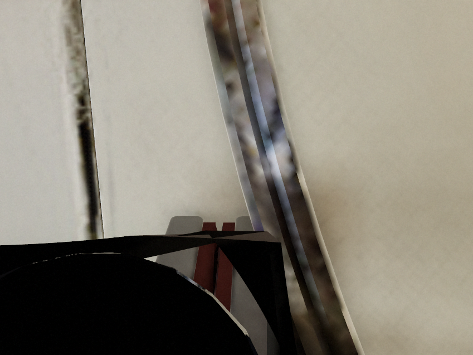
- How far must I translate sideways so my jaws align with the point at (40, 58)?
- Roughly 38 mm to the left for the point at (40, 58).
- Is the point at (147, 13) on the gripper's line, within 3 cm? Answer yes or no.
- No.
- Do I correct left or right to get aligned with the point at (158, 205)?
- Confirmed: left.
